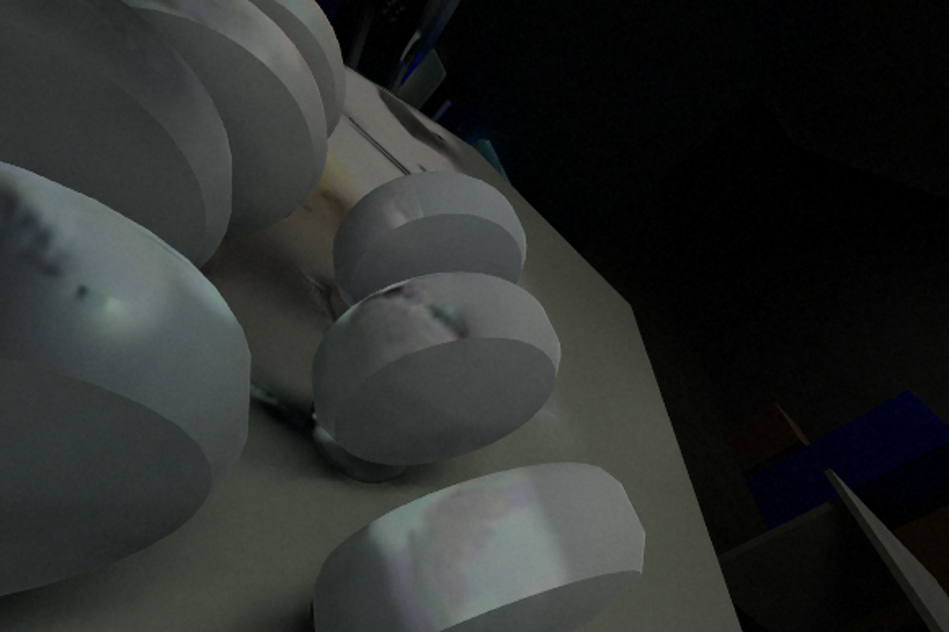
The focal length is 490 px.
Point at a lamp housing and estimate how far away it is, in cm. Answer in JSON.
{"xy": [461, 337], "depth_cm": 21.3}
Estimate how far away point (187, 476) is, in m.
0.12
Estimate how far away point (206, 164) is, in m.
0.17
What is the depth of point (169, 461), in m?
0.11
